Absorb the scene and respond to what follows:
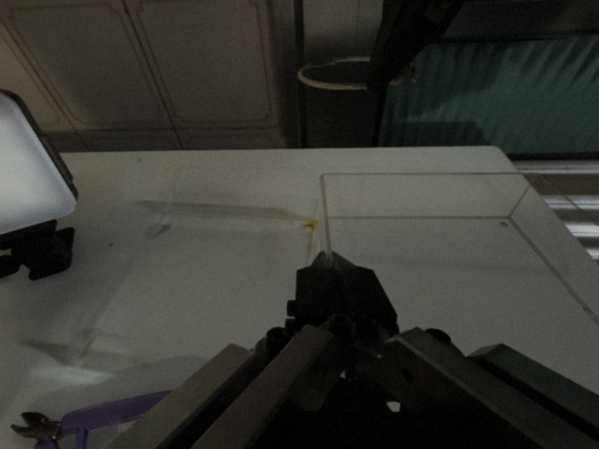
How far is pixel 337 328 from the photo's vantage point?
2.28 inches

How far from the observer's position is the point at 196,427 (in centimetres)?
3.6

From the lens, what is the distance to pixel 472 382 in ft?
0.13

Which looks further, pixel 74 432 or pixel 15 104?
pixel 15 104

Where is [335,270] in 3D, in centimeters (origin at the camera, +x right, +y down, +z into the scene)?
(1.3, 1.6, 9.6)

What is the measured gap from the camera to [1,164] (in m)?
0.15

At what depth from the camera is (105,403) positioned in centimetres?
12.9

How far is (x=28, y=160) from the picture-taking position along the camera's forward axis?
15.3cm

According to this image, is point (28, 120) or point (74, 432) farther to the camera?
point (28, 120)

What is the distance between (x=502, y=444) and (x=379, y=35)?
15.4 centimetres

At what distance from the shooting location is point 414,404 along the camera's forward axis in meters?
0.05

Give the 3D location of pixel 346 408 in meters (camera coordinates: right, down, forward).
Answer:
(0.010, 0.041, 0.062)

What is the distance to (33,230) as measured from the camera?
0.17m

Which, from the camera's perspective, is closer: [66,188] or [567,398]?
[567,398]

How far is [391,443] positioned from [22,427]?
0.17 meters

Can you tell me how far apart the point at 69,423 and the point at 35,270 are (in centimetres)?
10.6
